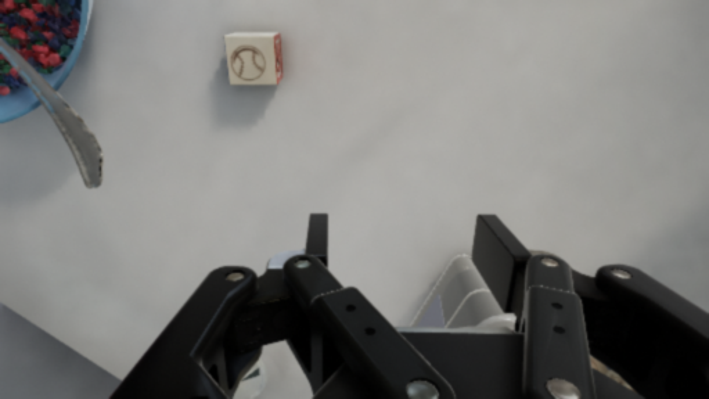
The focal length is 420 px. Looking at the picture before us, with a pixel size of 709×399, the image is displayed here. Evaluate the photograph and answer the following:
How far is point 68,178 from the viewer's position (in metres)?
0.322

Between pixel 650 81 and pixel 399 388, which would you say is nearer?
pixel 399 388

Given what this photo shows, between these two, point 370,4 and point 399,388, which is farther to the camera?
point 370,4

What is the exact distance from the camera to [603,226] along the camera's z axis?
0.355 m

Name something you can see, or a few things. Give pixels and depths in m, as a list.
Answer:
- letter block (259,63): 0.262 m
- spoon (74,137): 0.203 m

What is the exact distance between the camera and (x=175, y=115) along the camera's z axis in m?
0.304

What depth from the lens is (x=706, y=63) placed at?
0.301m

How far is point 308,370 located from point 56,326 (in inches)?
14.89

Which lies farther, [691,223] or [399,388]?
[691,223]

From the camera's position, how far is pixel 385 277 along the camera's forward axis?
37.0 centimetres

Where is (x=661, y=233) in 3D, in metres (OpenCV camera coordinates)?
(0.262, 0.029, 0.360)

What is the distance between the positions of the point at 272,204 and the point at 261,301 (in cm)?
22.7

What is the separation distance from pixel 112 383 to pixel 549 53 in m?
0.474

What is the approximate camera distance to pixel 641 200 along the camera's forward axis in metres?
0.346

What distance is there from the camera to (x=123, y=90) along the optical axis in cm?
29.6

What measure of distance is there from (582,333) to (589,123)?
0.274 m

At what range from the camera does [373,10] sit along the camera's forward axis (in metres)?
0.279

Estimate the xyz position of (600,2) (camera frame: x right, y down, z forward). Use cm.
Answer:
(16.4, -13.2, 28.1)
